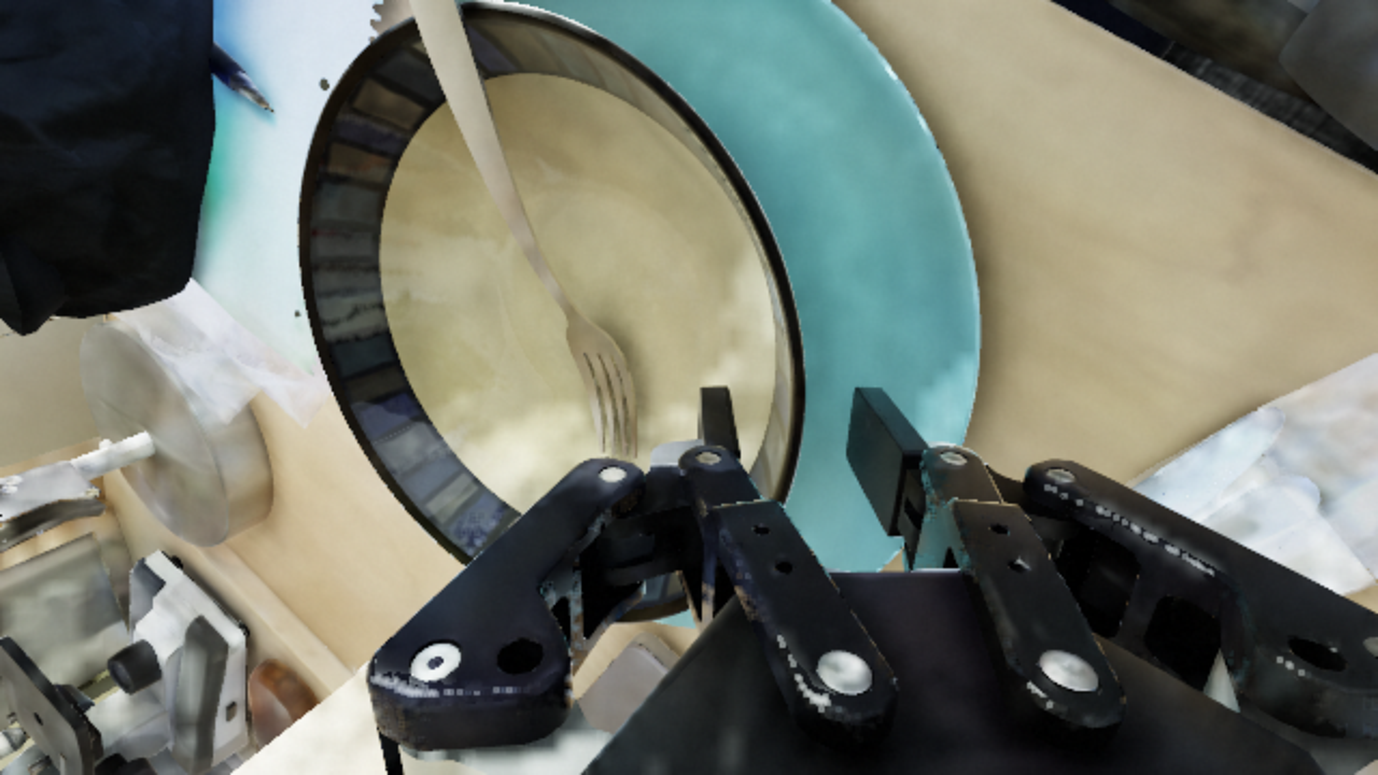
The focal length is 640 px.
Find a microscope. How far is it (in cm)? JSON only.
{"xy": [184, 685], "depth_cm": 52.5}
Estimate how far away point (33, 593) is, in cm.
54.3
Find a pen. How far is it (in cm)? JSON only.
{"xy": [225, 63], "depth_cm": 29.0}
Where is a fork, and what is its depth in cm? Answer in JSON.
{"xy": [591, 341], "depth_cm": 24.0}
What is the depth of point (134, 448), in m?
0.440
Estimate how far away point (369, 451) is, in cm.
26.1
